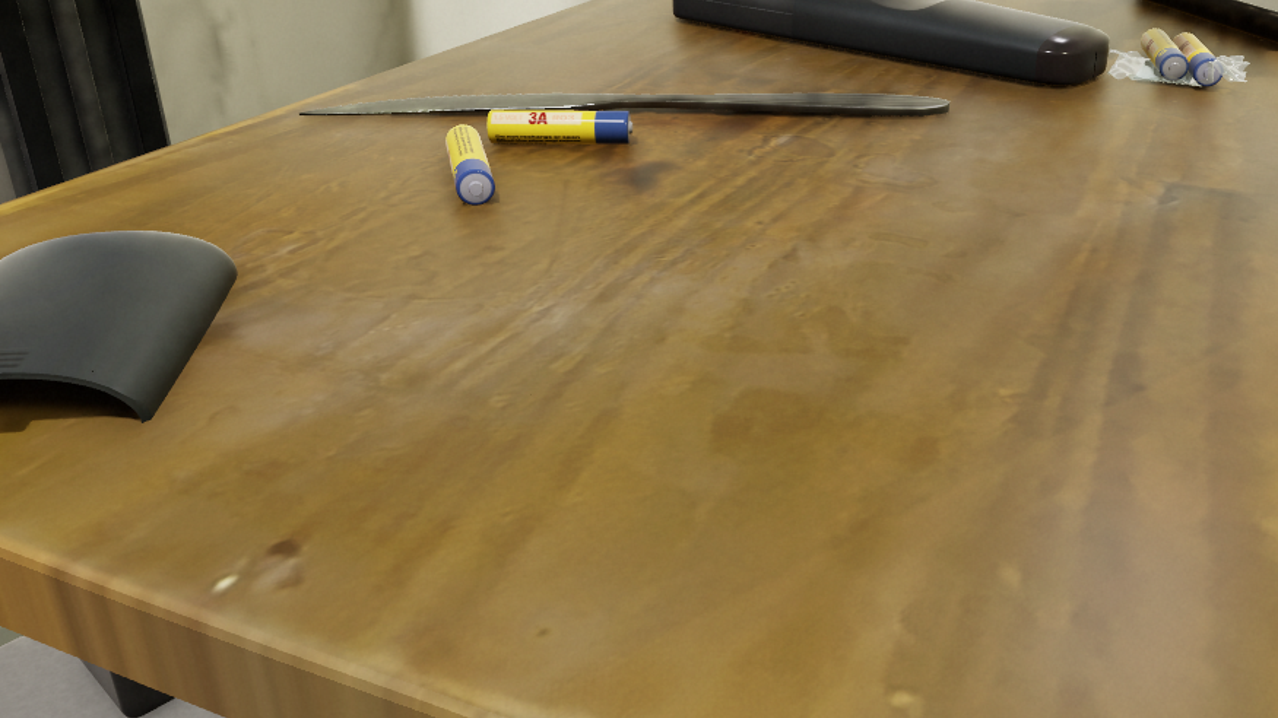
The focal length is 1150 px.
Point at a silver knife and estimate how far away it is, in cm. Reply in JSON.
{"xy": [823, 104], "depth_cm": 38.1}
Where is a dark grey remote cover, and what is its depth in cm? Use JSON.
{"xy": [101, 327], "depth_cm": 21.7}
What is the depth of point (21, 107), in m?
0.714
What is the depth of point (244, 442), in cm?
20.2
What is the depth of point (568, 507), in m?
0.185
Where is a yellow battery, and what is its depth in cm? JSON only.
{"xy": [598, 132], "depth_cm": 35.1}
